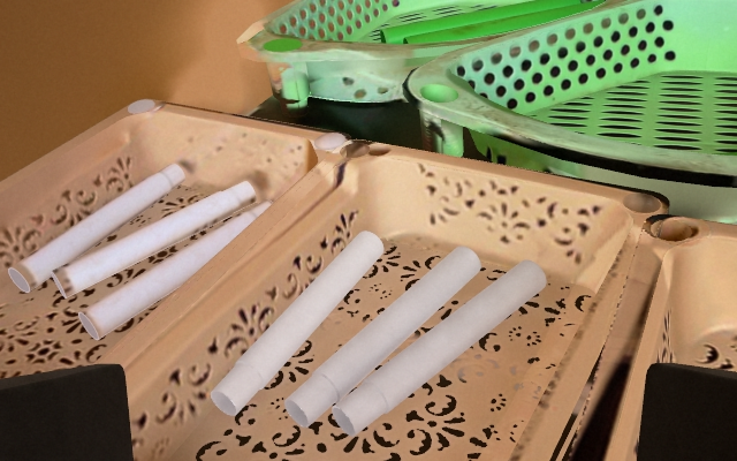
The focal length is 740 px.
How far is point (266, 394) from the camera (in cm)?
36.8
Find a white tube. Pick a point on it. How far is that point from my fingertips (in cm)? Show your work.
Where the fingertips would meet: pixel (385, 418), depth ≈ 8.3 cm
White tube: pixel (375, 387), depth ≈ 34.0 cm
Ahead = object depth − fingertip depth = 34.0 − 8.3 = 25.7 cm
Right of the fingertips ≈ 0.2 cm
Down from the fingertips ≈ 5.1 cm
Distance = √(ahead² + right² + down²) = √(25.7² + 0.2² + 5.1²) = 26.2 cm
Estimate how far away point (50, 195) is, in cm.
49.3
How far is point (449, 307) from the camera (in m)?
0.41
